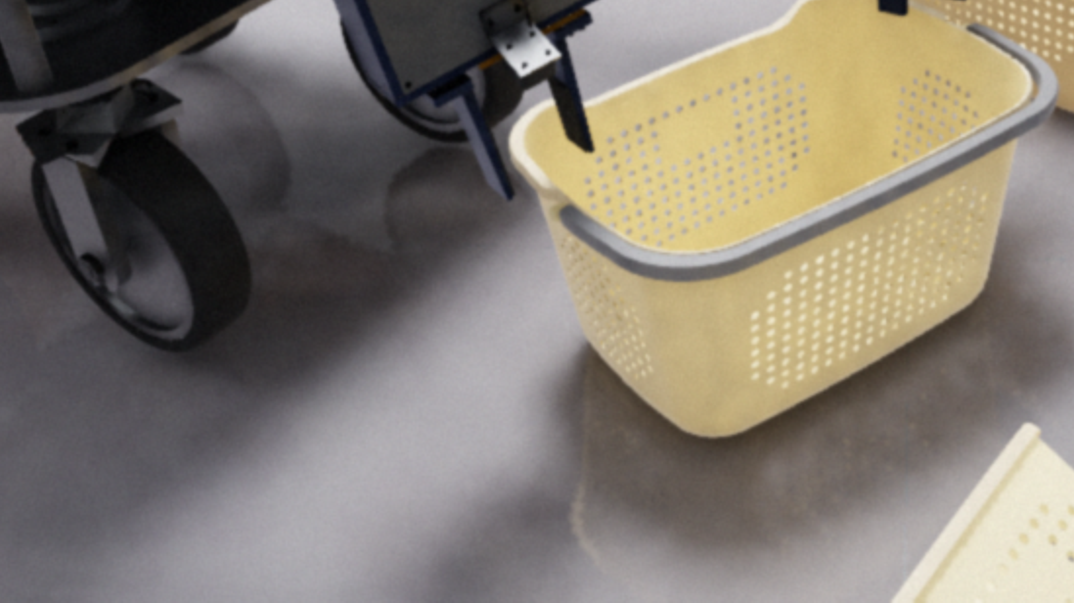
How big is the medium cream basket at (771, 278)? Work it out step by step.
Actual span: about 34.9 cm
Edges: (571, 296), (1058, 92)
Span in pixels = sqrt((1058 - 571)^2 + (296 - 92)^2) = 528 px
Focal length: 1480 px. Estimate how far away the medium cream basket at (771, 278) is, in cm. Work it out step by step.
Depth = focal length * actual span / span in pixels = 1480 * 34.9 / 528 = 97.8 cm
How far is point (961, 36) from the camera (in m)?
1.063
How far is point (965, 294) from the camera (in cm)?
105.8
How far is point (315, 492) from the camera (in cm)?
97.6
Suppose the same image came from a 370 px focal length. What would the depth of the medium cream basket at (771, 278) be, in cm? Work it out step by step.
Depth = focal length * actual span / span in pixels = 370 * 34.9 / 528 = 24.5 cm
